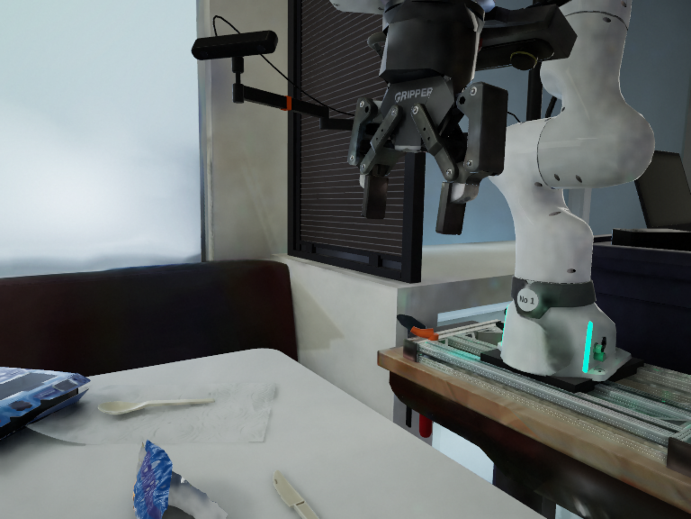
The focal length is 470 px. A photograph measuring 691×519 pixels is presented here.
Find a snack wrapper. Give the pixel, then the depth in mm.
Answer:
[155,486], 409 mm

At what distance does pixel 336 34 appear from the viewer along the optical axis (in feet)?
4.566

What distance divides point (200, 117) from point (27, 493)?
1.352 meters

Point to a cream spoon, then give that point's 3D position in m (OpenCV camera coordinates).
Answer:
(108,408), at (-0.317, 0.199, 0.631)

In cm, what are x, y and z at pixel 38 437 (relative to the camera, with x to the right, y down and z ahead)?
(-37.1, 21.4, 57.0)

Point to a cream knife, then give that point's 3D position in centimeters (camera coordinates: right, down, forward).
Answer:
(304,511), at (-3.7, 23.0, 43.2)

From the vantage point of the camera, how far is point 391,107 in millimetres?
373

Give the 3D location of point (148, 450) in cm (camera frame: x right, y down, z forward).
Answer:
(-19.1, 18.5, 45.8)

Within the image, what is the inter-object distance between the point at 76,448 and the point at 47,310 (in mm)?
803

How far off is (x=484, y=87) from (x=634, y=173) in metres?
0.441

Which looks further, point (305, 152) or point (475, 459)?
point (475, 459)

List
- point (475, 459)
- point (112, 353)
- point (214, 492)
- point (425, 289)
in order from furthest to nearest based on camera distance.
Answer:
point (475, 459)
point (112, 353)
point (425, 289)
point (214, 492)

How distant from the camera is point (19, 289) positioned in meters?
1.177

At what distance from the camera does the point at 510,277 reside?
4.450 feet

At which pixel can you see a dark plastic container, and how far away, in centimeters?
(607,250), 88.0 centimeters

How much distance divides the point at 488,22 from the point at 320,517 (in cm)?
44.5

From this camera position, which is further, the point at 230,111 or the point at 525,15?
the point at 230,111

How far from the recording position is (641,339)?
880mm

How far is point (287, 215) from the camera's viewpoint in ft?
5.539

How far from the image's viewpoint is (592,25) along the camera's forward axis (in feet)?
2.231

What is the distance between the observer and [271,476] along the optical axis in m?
0.495
